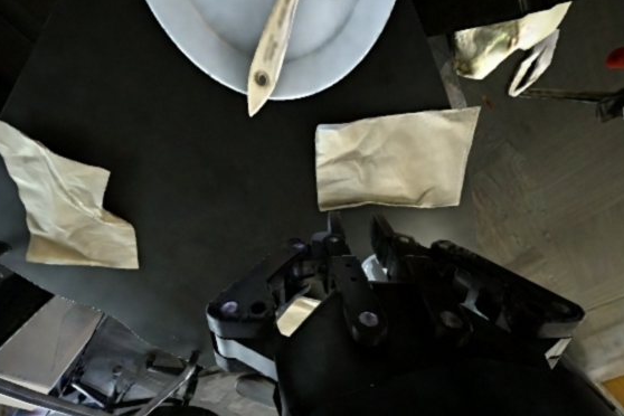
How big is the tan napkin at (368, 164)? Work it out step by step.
True span: about 16.3 cm
Edges: (315, 169), (467, 156)
Apparent span = sqrt((467 - 315)^2 + (169 - 156)^2) = 153 px
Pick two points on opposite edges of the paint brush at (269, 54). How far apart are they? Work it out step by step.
True span: about 2.1 cm
Edges: (256, 50), (283, 58)
Apparent span = sqrt((283 - 256)^2 + (58 - 50)^2) = 28 px
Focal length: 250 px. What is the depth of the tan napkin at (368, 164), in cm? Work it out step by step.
Distance from the camera = focal length * true span / apparent span = 250 * 16.3 / 153 = 26.6 cm
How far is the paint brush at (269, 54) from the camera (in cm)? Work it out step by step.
Distance from the camera = focal length * true span / apparent span = 250 * 2.1 / 28 = 18.8 cm
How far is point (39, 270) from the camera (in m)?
0.31
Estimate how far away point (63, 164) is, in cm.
21.4
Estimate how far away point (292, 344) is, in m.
0.08
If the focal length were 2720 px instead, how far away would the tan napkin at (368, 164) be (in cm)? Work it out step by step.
Distance from the camera = focal length * true span / apparent span = 2720 * 16.3 / 153 = 289.8 cm
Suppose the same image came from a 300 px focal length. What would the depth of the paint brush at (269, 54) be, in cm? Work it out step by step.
Distance from the camera = focal length * true span / apparent span = 300 * 2.1 / 28 = 22.5 cm
